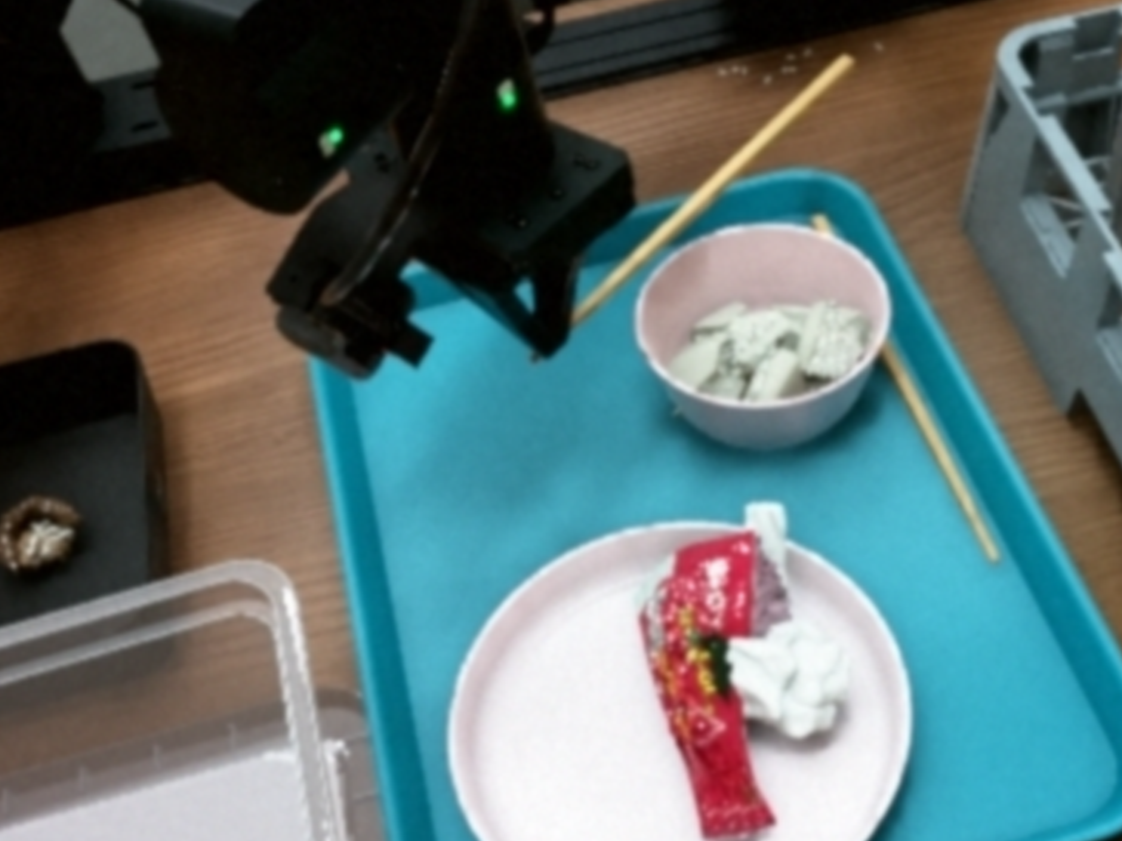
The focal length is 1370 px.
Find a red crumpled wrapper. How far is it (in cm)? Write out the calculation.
Position in the image: (698, 617)
Edges: (696, 542), (768, 827)
Apparent span = √((768 - 696)² + (827 - 542)²) = 294 px
Actual span ≈ 12.4 cm
Depth = focal length × actual span / apparent span = 1370 × 12.4 / 294 = 57.8 cm
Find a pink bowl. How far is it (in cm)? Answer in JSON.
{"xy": [787, 272], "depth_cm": 68.1}
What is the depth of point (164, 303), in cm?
74.7
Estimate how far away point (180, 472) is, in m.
0.675
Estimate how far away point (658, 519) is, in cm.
63.2
